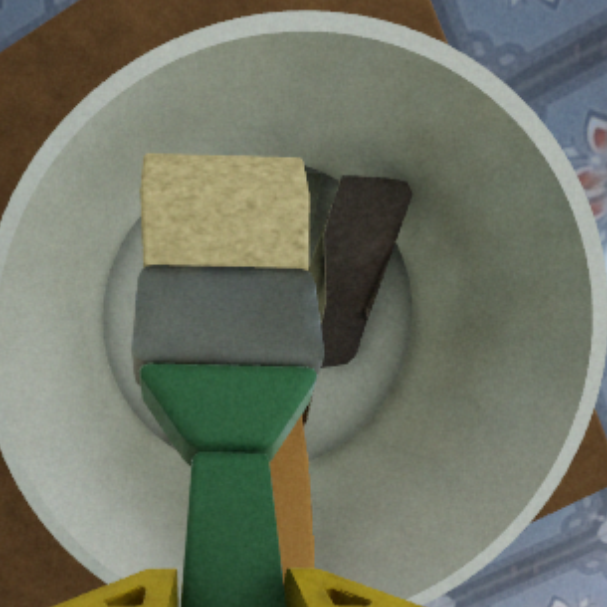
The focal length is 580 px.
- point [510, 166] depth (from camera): 21.0 centimeters
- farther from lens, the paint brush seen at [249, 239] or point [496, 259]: point [496, 259]
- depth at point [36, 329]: 20.5 centimeters
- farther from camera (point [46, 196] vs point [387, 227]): point [387, 227]
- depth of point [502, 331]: 24.7 centimeters
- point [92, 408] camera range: 25.1 centimeters
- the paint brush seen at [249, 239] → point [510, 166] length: 10.6 centimeters
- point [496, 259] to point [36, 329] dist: 17.7 centimeters
